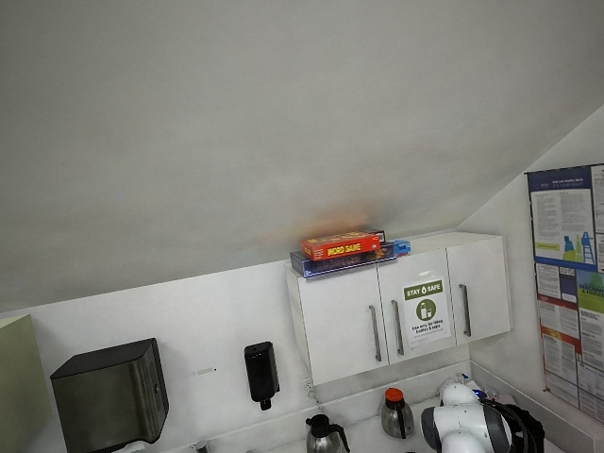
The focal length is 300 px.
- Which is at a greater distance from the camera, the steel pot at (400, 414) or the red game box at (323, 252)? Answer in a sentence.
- Measured from the camera, the farther of the steel pot at (400, 414) and the red game box at (323, 252) is the steel pot.
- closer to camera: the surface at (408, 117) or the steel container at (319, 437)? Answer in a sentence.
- Between the steel container at (319, 437) and the surface at (408, 117), the nearer to the camera turns out to be the surface at (408, 117).
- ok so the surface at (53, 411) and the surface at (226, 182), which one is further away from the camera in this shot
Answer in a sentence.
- Out of the surface at (53, 411) and the surface at (226, 182), the one further from the camera is the surface at (53, 411).
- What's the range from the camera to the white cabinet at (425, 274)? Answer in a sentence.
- The white cabinet at (425, 274) is at a depth of 1.30 m.
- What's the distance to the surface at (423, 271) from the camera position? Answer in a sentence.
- In this image, the depth of the surface at (423, 271) is roughly 1.30 m.
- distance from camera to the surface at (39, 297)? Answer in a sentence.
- The camera sees the surface at (39, 297) at a depth of 1.20 m.
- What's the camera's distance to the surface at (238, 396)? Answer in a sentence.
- From the lens, the surface at (238, 396) is about 1.47 m away.
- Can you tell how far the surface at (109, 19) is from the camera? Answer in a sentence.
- The scene depth at the surface at (109, 19) is 0.45 m.
